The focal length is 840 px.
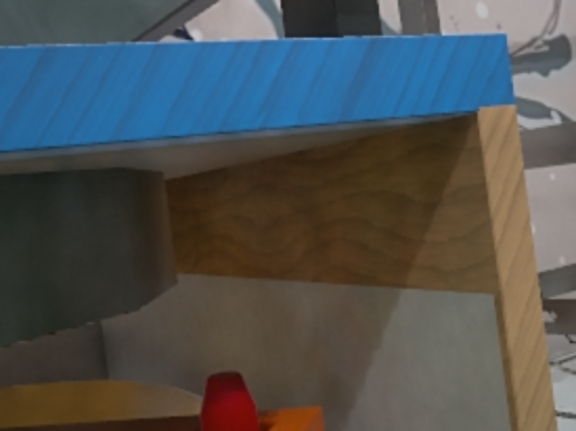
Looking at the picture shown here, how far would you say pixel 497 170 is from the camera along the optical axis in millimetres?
127

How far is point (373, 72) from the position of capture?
0.385 ft

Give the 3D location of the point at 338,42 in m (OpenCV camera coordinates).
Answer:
(0.007, -0.024, 0.115)

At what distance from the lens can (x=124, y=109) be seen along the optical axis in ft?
0.330

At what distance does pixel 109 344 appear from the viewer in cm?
32.8

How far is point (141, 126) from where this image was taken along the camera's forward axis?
3.99 inches

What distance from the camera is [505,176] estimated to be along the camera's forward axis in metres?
0.128

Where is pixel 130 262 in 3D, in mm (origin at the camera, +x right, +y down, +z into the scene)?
(-28, 8, 152)

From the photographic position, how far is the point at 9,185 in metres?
0.131

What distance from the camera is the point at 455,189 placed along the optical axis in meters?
0.133

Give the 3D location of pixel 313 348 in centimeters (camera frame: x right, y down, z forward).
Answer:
(0.6, 2.9, 18.2)

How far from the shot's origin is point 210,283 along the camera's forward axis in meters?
0.229
